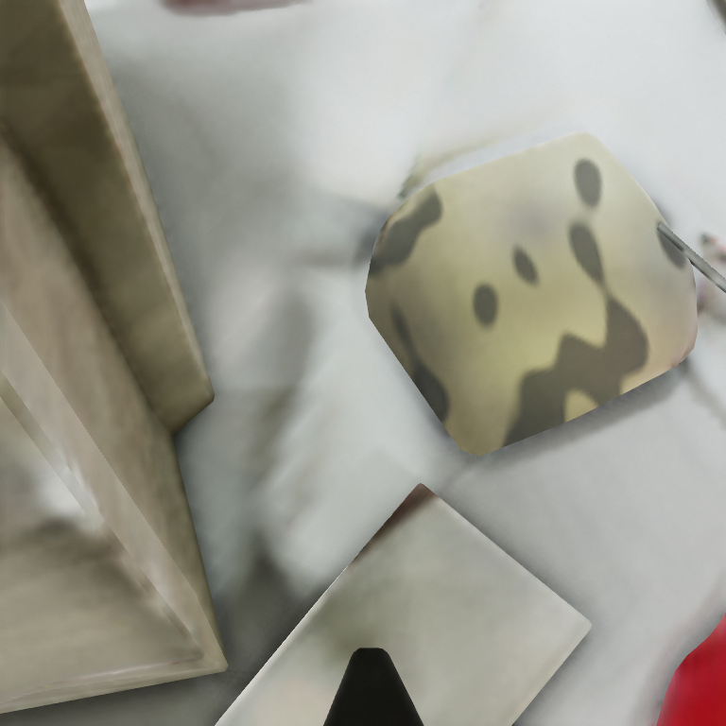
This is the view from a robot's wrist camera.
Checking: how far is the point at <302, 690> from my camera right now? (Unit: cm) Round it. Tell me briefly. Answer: Roughly 13 cm from the viewpoint.
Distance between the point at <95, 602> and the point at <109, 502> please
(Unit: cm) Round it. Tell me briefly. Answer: Estimated: 2 cm.
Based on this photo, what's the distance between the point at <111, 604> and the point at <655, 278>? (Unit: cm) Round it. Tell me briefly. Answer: Approximately 13 cm.
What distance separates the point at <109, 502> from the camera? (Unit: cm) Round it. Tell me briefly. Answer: Looks like 9 cm.
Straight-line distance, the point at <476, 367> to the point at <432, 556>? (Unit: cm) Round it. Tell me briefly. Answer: Around 4 cm.
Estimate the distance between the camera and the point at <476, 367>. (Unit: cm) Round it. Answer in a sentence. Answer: The camera is 16 cm from the point at <476, 367>.
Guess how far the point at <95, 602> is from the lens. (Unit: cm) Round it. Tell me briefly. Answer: Around 10 cm.
